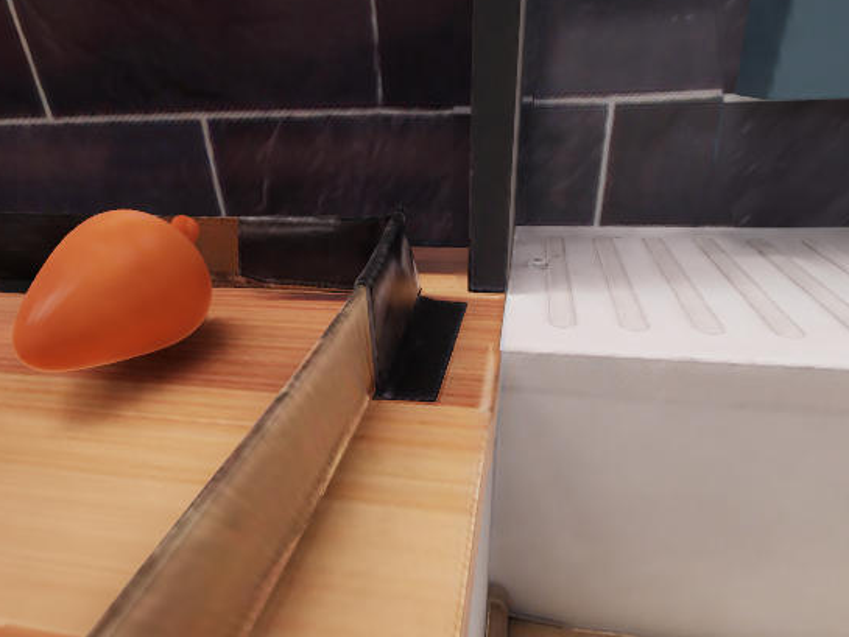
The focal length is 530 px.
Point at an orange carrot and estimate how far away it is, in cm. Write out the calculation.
Pixel: (75, 320)
Endpoints: (18, 308), (206, 265)
Span in pixels = √((206 − 18)² + (308 − 265)²) = 193 px
True span ≈ 3.9 cm
Depth = focal length × true span ÷ span in pixels = 530 × 3.9 ÷ 193 = 10.7 cm
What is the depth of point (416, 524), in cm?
8.1
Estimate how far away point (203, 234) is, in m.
0.17
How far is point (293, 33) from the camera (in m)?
0.18
